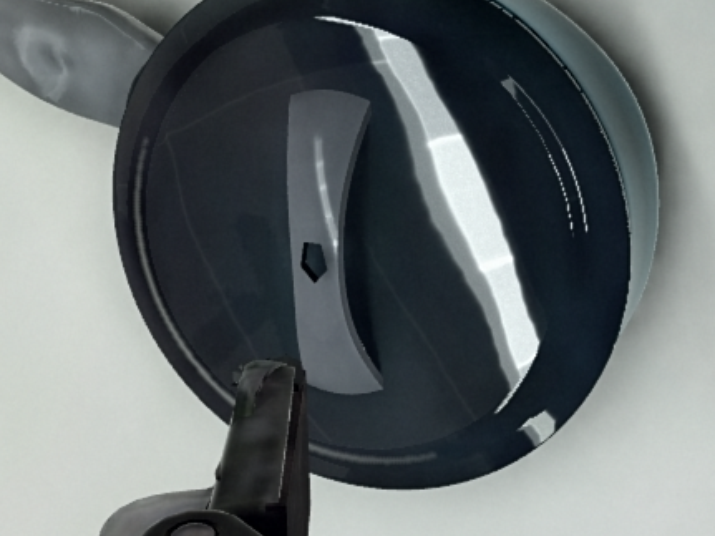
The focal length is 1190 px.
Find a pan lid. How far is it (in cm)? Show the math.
Position in the image: (281, 199)
Opposite edges: (134, 84), (610, 355)
Apparent span = √((610 − 134)² + (355 − 84)²) = 548 px
Physical span ≈ 11.2 cm
Distance = focal length × physical span ÷ apparent span = 1190 × 11.2 ÷ 548 = 24.3 cm
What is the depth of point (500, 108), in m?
0.219
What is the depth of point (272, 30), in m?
0.233
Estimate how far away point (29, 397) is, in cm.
32.7
